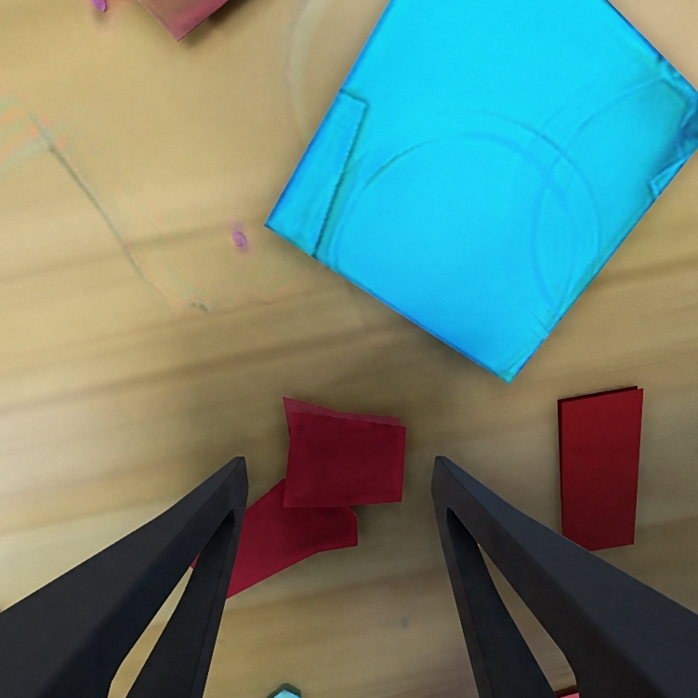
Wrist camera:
[INFO] depth at the surface at x=495, y=643 (cm): 8
[INFO] more distant of the bright blue sheet at x=421, y=165 / the red paper strip at x=599, y=480: red paper strip
[INFO] the red scrap at x=335, y=480 z distance from camera (cm): 12
[INFO] range delta the surface at x=300, y=550 minus the surface at x=436, y=251 (cm): 3
[INFO] viewer distance to the surface at x=55, y=659 (cm): 4
[INFO] the surface at x=396, y=187 observed depth (cm): 9
